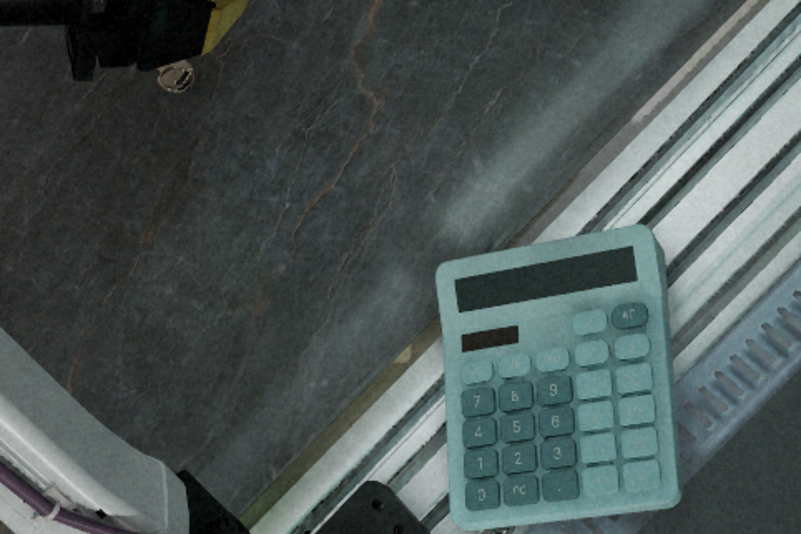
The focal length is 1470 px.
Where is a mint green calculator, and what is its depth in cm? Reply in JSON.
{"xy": [552, 325], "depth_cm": 76.7}
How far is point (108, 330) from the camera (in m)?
0.915
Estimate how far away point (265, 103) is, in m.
0.910
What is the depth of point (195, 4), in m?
0.778
